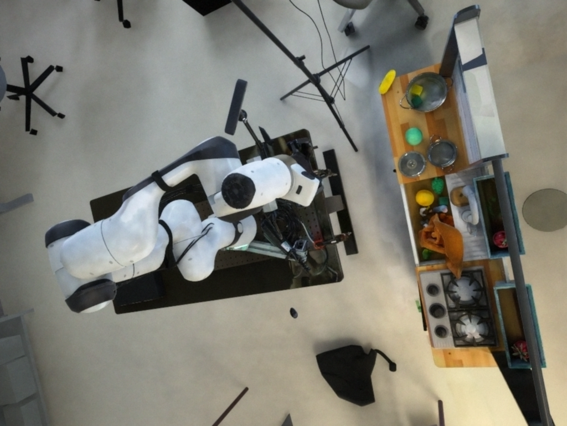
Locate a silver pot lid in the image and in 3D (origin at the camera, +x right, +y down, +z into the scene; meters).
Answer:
[412, 164], at (0.482, -0.181, 1.308)

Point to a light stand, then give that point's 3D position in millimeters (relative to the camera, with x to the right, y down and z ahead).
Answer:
(316,80), at (153, -607, 1601)

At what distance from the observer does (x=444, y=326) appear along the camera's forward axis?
131.3cm

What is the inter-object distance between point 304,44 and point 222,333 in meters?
1.919

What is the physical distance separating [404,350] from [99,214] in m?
1.790

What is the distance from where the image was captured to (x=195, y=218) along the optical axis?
106.3cm

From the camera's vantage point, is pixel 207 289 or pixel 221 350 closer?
pixel 207 289

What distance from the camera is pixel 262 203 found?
677mm

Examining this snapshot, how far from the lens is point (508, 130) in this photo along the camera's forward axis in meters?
1.687

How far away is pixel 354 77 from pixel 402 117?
73.0 cm

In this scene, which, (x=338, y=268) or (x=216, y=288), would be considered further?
(x=216, y=288)

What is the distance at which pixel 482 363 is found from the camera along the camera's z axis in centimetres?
129.0

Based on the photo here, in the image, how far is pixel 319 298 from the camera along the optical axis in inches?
83.34

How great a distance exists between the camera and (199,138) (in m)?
2.352

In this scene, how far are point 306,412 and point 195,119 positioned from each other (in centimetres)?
203.3

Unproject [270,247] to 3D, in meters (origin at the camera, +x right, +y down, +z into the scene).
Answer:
(-0.051, 0.134, 1.374)

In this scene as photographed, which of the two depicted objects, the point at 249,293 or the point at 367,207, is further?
the point at 367,207

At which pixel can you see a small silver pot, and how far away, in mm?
(437, 151), 1288 mm

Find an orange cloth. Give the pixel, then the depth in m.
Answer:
(450, 247), 1.251 m

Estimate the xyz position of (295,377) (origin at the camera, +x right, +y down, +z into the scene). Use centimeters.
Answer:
(7.9, 104.0, 221.6)

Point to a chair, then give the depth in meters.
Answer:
(343, 26), 1.827 meters

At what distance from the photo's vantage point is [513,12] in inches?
64.73
